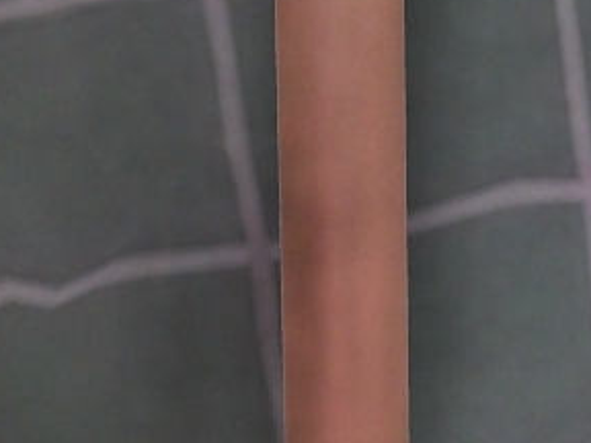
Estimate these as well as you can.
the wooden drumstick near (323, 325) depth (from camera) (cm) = 13.6
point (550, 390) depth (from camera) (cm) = 17.2
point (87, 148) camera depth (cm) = 16.6
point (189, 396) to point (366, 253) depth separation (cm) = 3.6
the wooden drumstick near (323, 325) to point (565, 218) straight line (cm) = 4.9
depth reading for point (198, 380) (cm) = 17.0
